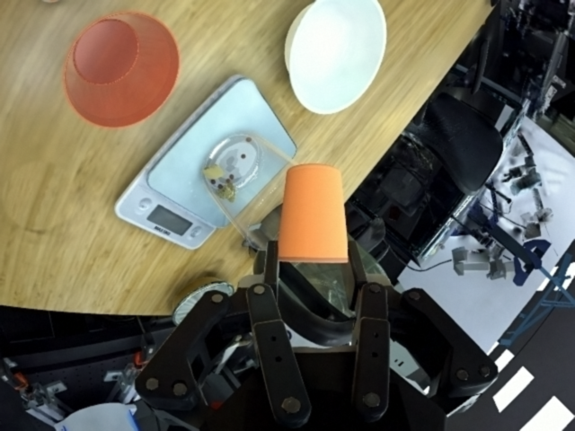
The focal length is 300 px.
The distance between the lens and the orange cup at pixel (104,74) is 0.198 m.
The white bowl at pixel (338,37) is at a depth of 0.328 m.
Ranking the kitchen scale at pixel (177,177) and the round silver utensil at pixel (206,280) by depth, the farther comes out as the round silver utensil.
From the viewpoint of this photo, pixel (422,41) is 0.449 m away.
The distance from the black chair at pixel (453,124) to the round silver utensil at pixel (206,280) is 1.127 m.
